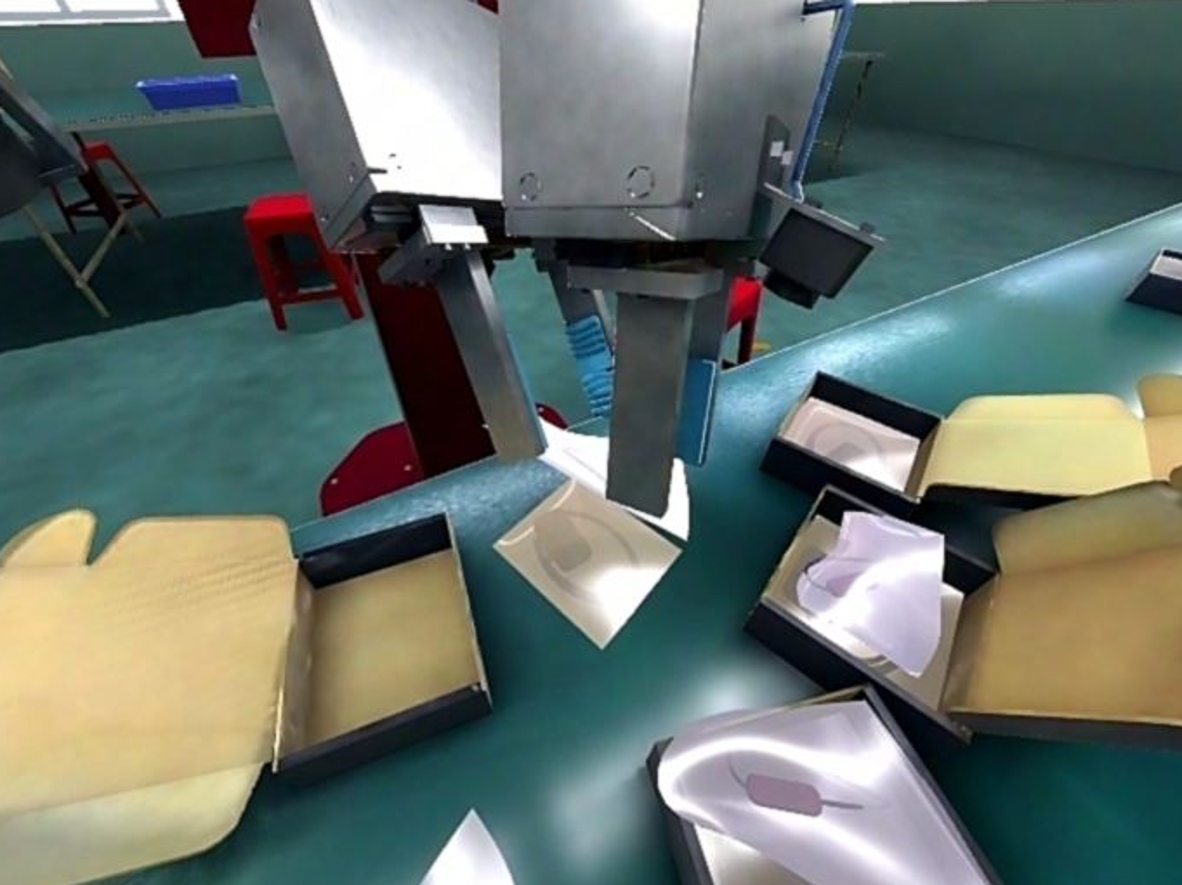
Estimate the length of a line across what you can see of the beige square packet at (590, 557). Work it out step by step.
Actual size ≈ 8.9 cm
Edge pixels: (533, 510), (642, 600)
Size in pixels = √((642 − 533)² + (600 − 510)²) = 141 px
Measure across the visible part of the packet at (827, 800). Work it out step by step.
Actual size ≈ 10.6 cm
Edge pixels: (665, 800), (939, 800)
Size in pixels = 939 − 665 = 274 px
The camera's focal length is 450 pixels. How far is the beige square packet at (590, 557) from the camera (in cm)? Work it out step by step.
Distance from the camera = focal length × actual size ÷ size in pixels = 450 × 8.9 ÷ 141 = 28.4 cm
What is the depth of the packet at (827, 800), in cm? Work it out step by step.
Distance from the camera = focal length × actual size ÷ size in pixels = 450 × 10.6 ÷ 274 = 17.4 cm
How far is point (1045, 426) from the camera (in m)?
0.287
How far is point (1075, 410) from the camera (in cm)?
28.7
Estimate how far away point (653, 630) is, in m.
0.256
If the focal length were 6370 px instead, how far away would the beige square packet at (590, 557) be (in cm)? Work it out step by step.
Distance from the camera = focal length × actual size ÷ size in pixels = 6370 × 8.9 ÷ 141 = 402.1 cm
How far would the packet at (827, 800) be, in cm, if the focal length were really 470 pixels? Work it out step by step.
Distance from the camera = focal length × actual size ÷ size in pixels = 470 × 10.6 ÷ 274 = 18.2 cm
